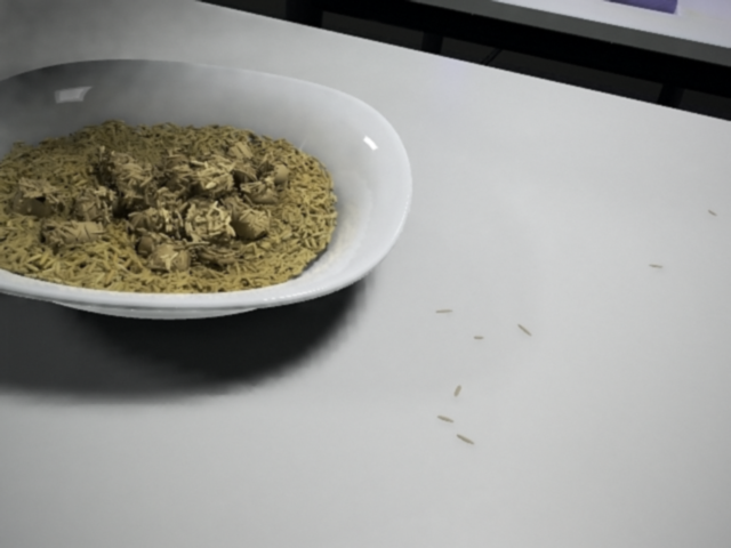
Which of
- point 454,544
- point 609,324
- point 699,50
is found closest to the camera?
point 454,544

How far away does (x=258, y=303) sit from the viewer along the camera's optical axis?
0.769 feet

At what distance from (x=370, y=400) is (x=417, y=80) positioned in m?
0.327

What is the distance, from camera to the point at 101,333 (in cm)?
27.2

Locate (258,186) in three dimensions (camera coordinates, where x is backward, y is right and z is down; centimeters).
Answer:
(-33.3, -5.0, -4.1)

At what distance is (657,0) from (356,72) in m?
0.335

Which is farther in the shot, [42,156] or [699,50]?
[699,50]

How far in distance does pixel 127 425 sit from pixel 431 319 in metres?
0.128

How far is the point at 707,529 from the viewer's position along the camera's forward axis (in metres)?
0.229

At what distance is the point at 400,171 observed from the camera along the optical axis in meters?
0.321

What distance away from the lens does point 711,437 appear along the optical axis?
0.860 feet

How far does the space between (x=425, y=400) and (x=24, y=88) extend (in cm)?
25.3

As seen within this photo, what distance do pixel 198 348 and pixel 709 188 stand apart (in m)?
0.324

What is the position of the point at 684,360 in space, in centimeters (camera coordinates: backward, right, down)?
(-29.7, 13.3, 3.6)

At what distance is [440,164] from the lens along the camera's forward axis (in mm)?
417

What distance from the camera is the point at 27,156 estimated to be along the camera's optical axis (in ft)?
1.091

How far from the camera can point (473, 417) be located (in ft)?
0.846

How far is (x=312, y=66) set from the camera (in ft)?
1.718

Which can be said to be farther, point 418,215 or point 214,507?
point 418,215

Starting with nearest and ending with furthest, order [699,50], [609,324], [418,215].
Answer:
[609,324]
[418,215]
[699,50]

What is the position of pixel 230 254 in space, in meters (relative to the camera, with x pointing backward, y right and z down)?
(-0.296, -0.056, -0.008)

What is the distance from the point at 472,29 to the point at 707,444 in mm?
527
